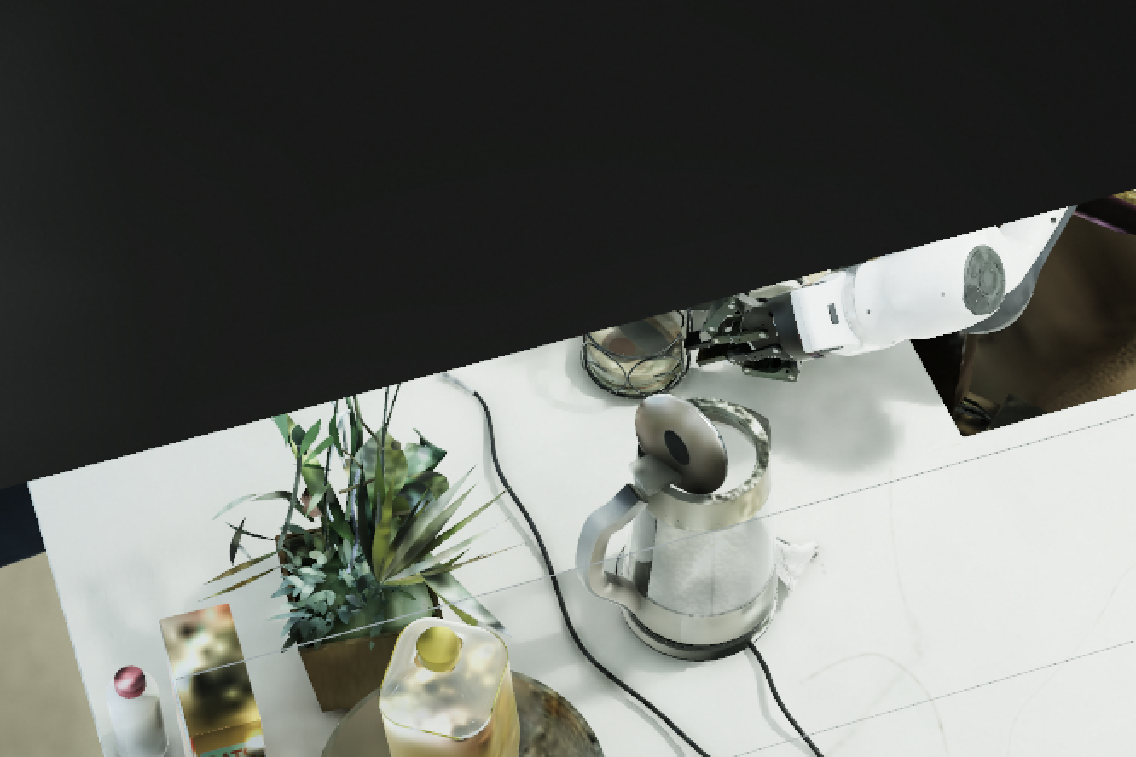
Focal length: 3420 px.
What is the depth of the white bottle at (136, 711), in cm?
322.3
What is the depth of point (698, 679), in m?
3.345
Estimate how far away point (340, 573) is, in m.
3.254
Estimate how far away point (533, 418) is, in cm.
356.1
